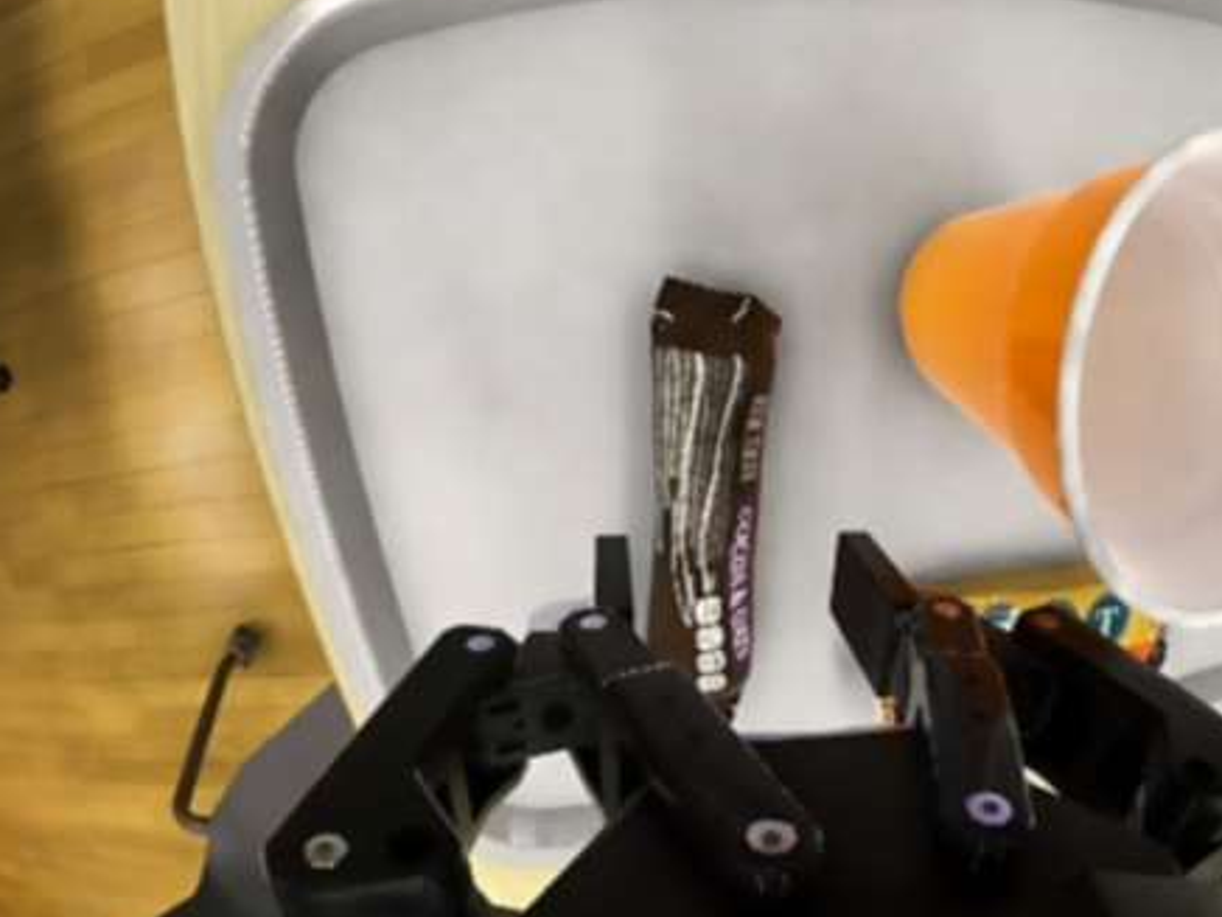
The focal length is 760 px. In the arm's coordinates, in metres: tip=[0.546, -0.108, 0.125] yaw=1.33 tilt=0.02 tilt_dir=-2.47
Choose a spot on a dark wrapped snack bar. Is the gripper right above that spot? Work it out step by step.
Dark wrapped snack bar: at (716, 475)
Where the gripper would land: (711, 516)
Offset right in the image ≈ 0.001 m
Offset up in the image ≈ 0.012 m
Image right, in the arm's axes = (cos(yaw), sin(yaw)) = (cos(1.33), sin(1.33)) = (0.238, 0.971)
Image up, in the arm's axes = (-sin(yaw), cos(yaw)) = (-0.971, 0.238)
Move = offset right · image right + offset up · image up = 0.001 · (0.238, 0.971) + 0.012 · (-0.971, 0.238) = (-0.011, 0.004) m
Target = tip + move = (0.546, -0.108) + (-0.011, 0.004) = (0.535, -0.104) m
Length of the move = √((-0.011)² + 0.004²) = 0.012 m
Lined up (within 0.02 m)? 0.012 < 0.02, so yes
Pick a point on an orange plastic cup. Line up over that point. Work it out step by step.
Orange plastic cup: at (1144, 396)
Where the gripper would land: (711, 516)
Offset right in the image ≈ 0.116 m
Offset up in the image ≈ 0.043 m
Image right, in the arm's axes = (cos(yaw), sin(yaw)) = (cos(1.33), sin(1.33)) = (0.238, 0.971)
Image up, in the arm's axes = (-sin(yaw), cos(yaw)) = (-0.971, 0.238)
Move = offset right · image right + offset up · image up = 0.116 · (0.238, 0.971) + 0.043 · (-0.971, 0.238) = (-0.014, 0.123) m
Target = tip + move = (0.546, -0.108) + (-0.014, 0.123) = (0.532, 0.015) m
Length of the move = √((-0.014)² + 0.123²) = 0.124 m
Lined up to begin with (within 0.02 m)? 0.124 ≥ 0.02, so no
